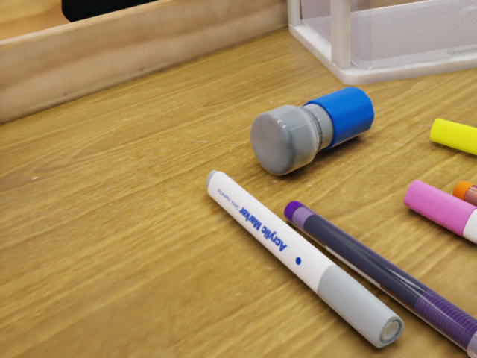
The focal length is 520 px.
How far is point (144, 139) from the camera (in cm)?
32.3
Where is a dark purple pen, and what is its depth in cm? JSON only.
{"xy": [381, 276], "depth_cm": 18.3}
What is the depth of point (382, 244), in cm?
21.1
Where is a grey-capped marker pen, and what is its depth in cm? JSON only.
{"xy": [299, 255], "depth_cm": 19.3}
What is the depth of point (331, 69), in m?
0.392
